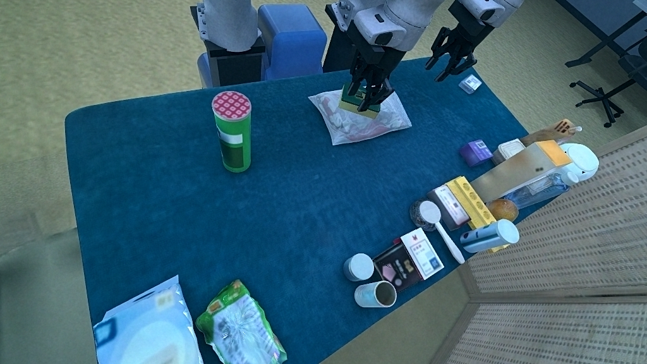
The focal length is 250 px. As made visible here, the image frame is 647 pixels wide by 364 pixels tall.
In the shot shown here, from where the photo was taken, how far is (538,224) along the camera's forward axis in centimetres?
105.4

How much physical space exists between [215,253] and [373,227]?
0.368m

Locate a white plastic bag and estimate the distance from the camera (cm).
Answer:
[347, 127], 69.2 cm

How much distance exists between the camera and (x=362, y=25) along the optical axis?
429 mm

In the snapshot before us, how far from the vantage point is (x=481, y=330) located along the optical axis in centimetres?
115.1

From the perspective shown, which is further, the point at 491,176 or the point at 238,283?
the point at 491,176

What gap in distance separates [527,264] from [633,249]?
0.354 meters

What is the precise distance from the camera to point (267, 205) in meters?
0.581

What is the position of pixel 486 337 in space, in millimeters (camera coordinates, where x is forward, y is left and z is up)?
(1100, -722, -688)

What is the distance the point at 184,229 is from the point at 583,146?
3.932 feet

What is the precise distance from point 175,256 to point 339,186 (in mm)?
396

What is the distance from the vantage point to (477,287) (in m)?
1.359

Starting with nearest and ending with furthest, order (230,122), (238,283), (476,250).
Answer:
(230,122)
(238,283)
(476,250)

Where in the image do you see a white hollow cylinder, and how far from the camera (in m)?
[367,292], 0.481 m

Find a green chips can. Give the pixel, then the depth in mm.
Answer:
(239, 144), 499 mm

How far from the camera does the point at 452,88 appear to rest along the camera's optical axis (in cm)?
98.7

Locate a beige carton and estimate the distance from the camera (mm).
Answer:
(541, 153), 588 mm

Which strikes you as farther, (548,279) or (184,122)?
(548,279)

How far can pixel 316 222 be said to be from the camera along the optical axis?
1.945ft

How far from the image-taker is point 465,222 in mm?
671

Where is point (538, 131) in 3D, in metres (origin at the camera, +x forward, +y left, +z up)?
(0.811, -0.702, 0.164)
